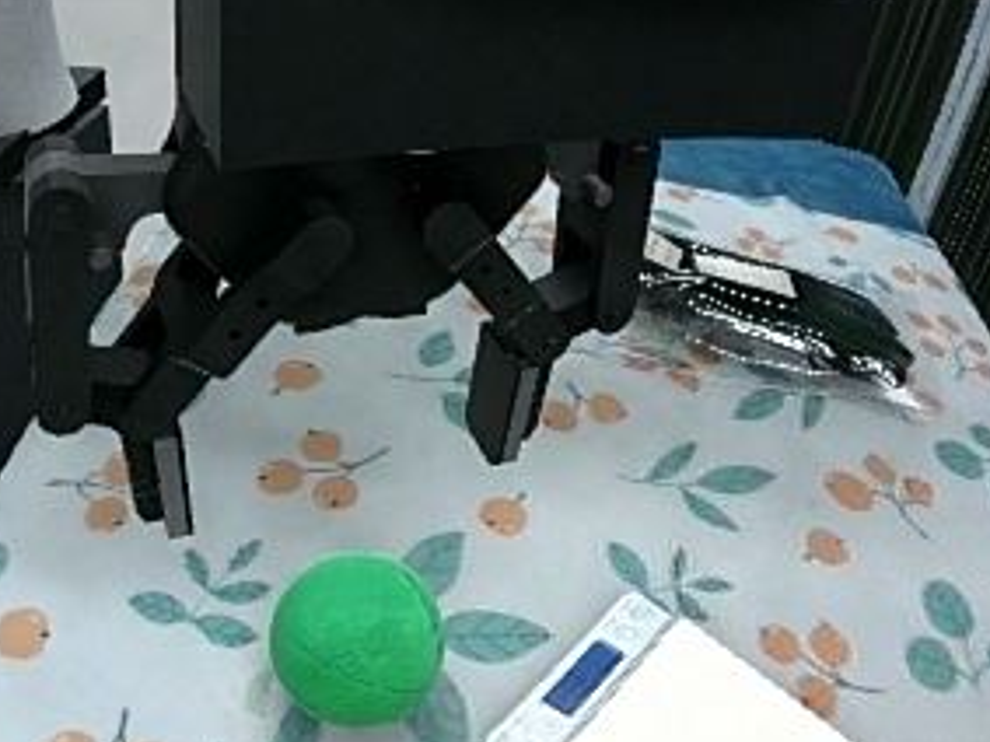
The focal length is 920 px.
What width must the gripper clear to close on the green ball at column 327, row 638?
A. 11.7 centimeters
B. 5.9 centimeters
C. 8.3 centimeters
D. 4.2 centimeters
B

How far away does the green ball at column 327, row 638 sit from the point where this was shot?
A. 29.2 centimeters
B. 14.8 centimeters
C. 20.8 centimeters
A

